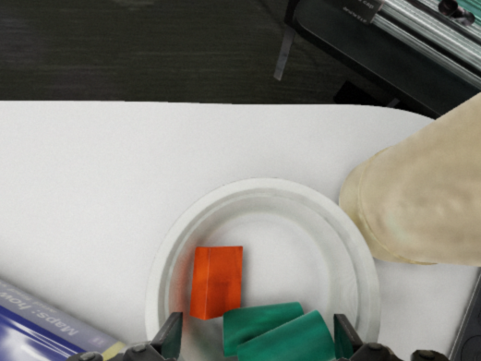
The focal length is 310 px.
Is the green block at 276,358 less than 0.51 inches from where the fingers end? Answer: No
Does the extended centerline of the gripper come within 0.83 inches of the red block at 216,301? Answer: No
I need to line up with pixel 90,297. How far sideways? [inches] Just the number. Use signs: + is right. Answer: -5.3
Distance from the jaw tips to pixel 318,146 along the approach axis? [inches] Just the number. Answer: 4.3
What's the remaining forward stroke to the red block at 216,301? [inches] Just the number. Answer: 1.8
Along the gripper's forward direction, how far do the fingertips have left to pixel 90,297? [inches] Just the number. Answer: 2.6
Looking at the gripper, is pixel 318,146 off to its left or its right? Answer: right
